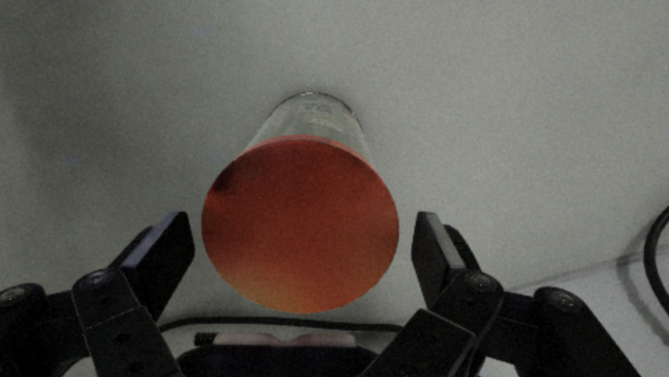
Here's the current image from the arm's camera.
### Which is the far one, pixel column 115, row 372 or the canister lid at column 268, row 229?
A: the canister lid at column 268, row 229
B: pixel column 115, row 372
A

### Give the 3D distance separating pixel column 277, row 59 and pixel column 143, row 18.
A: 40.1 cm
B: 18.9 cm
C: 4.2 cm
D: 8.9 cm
D

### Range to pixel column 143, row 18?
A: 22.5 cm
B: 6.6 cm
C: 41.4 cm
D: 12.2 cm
A

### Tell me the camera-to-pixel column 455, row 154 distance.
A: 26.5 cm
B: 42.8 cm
A

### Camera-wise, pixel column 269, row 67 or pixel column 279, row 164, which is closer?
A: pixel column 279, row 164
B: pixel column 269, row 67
A

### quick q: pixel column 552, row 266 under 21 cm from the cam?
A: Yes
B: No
B

